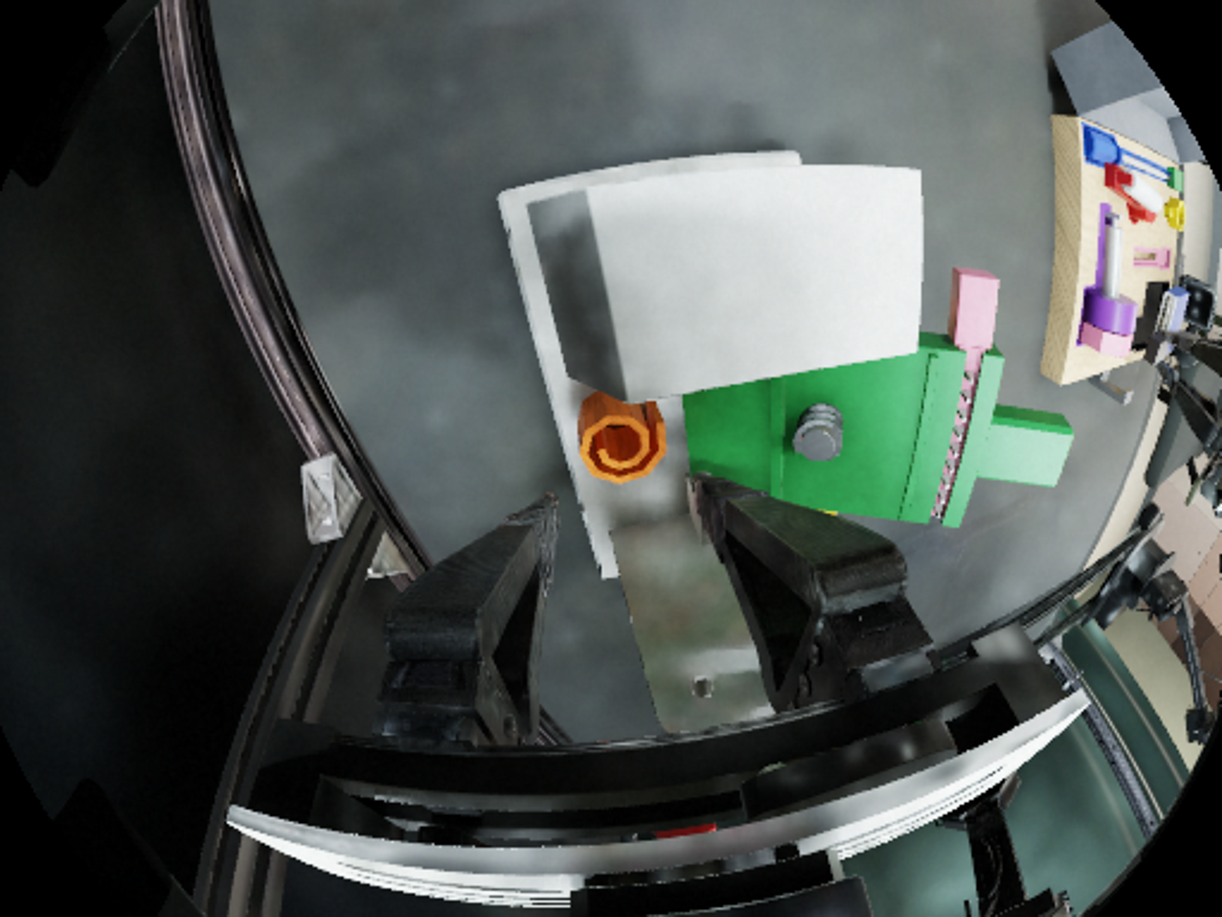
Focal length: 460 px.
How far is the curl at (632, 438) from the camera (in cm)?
17.2
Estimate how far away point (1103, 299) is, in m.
0.152
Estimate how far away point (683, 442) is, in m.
0.203
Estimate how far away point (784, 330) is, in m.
0.056
